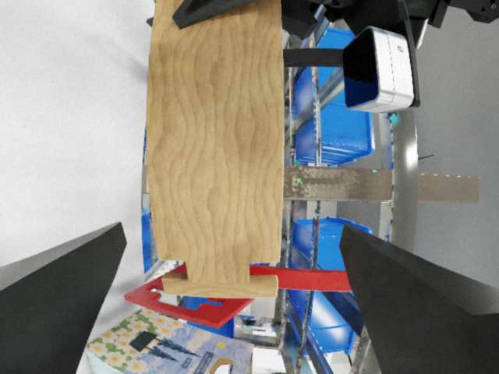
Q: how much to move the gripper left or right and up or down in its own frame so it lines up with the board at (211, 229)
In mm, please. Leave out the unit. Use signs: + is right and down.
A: -12, 16
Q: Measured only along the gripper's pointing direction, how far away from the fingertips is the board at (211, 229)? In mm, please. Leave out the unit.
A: 33
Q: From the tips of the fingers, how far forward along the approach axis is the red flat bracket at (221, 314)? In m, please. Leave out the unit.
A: 0.046
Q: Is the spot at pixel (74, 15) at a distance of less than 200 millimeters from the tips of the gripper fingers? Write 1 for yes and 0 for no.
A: 0
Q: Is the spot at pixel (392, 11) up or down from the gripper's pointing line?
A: up
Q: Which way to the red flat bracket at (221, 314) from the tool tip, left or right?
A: left
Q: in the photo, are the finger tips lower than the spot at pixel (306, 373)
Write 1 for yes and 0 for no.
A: 0
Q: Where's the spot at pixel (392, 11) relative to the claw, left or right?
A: right
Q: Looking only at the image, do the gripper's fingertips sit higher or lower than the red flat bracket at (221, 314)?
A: higher
